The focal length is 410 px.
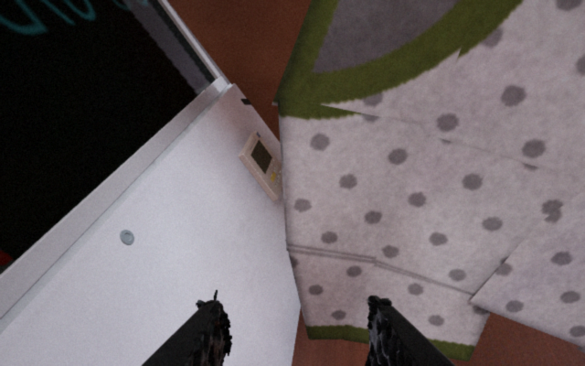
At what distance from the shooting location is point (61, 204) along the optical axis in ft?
1.562

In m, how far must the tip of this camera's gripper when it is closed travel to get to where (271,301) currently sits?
0.586

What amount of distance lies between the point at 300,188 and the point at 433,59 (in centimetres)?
8.0

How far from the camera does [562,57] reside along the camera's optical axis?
146 millimetres

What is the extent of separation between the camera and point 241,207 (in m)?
0.714

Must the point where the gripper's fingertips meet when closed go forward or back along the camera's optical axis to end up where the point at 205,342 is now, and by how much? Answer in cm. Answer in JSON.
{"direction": "back", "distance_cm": 2.1}

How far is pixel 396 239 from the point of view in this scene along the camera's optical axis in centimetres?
20.8

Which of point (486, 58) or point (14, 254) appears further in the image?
point (14, 254)

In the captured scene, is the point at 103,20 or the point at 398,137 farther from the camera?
the point at 103,20

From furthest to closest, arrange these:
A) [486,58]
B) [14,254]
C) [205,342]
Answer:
[14,254], [486,58], [205,342]

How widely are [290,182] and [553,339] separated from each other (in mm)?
406

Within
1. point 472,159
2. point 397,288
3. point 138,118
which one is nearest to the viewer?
point 472,159

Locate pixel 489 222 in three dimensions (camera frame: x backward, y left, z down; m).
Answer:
(-0.189, -0.092, 0.019)

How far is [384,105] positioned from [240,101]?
0.780m

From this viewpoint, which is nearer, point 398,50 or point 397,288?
point 398,50

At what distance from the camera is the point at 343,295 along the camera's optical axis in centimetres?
23.3

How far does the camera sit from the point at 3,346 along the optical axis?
31.7cm

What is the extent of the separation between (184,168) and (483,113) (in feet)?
1.699

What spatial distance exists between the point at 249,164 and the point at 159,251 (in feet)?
1.052

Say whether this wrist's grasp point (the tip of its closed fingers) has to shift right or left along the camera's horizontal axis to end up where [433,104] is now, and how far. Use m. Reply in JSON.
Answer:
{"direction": "right", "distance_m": 0.056}

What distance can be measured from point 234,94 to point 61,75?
0.390 meters

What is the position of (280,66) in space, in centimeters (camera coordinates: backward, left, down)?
(-89.6, 2.7, -25.8)

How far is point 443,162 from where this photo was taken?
17.9 centimetres

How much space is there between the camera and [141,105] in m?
0.687

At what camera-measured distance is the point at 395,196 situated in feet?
0.636

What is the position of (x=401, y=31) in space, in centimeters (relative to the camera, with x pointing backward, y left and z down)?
(-15.0, -4.1, -5.6)

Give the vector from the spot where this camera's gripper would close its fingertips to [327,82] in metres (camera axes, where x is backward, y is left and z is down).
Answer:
(-0.065, -0.013, -0.074)
